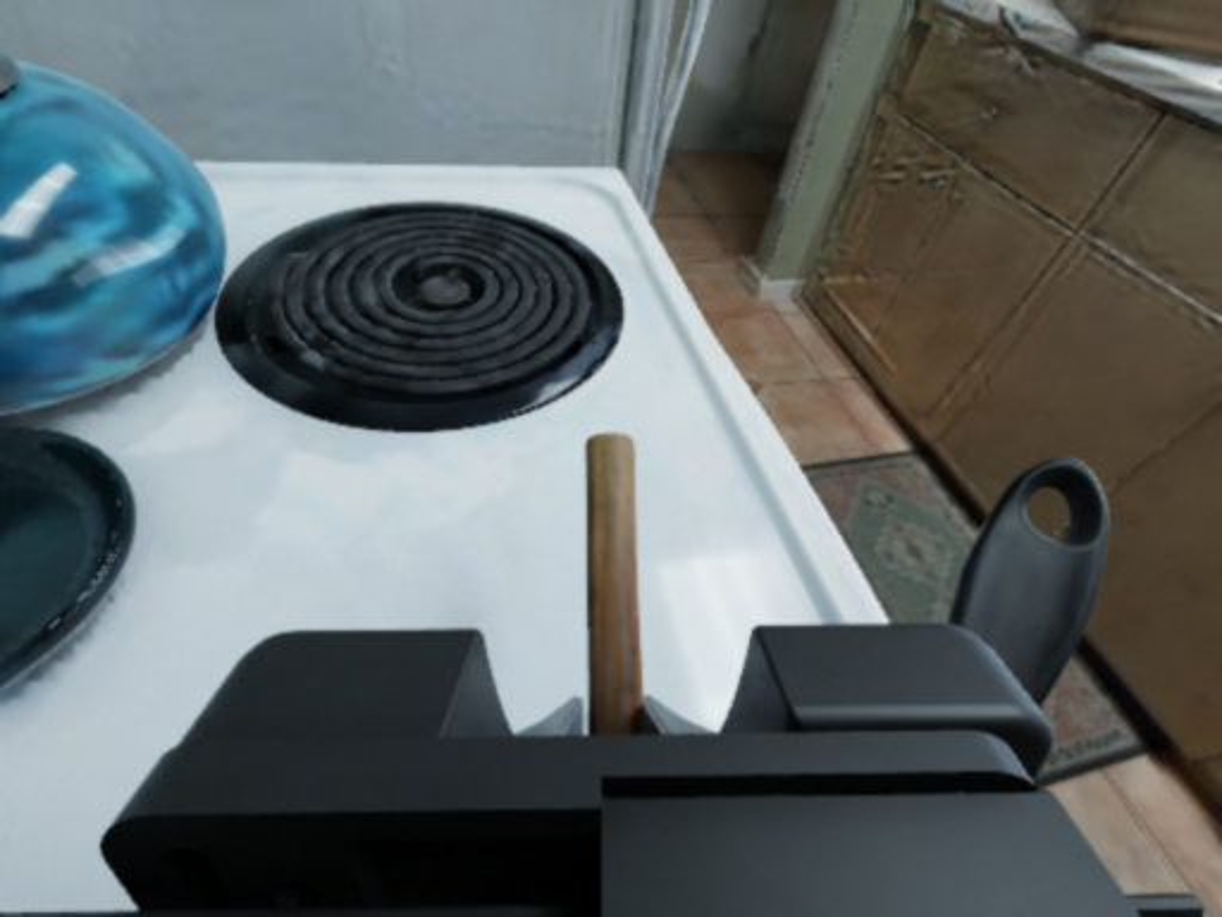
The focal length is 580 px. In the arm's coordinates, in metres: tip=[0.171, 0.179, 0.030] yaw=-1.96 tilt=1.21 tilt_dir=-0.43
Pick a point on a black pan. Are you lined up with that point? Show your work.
Black pan: at (1029, 591)
Spot straight below the gripper: (587, 775)
Offset right in the image: about 0.118 m
Offset up in the image: about 0.028 m
Image right, in the arm's axes = (cos(yaw), sin(yaw)) = (cos(-1.96), sin(-1.96)) = (-0.379, -0.925)
Image up, in the arm's axes = (-sin(yaw), cos(yaw)) = (0.925, -0.379)
Move = offset right * image right + offset up * image up = 0.118 * (-0.379, -0.925) + 0.028 * (0.925, -0.379) = (-0.019, -0.120) m
Target = tip + move = (0.171, 0.179) + (-0.019, -0.120) = (0.152, 0.059) m
Distance to move = sqrt((-0.019)^2 + (-0.120)^2) = 0.121 m
Lined up (within 0.02 m)? 0.121 >= 0.02, so no
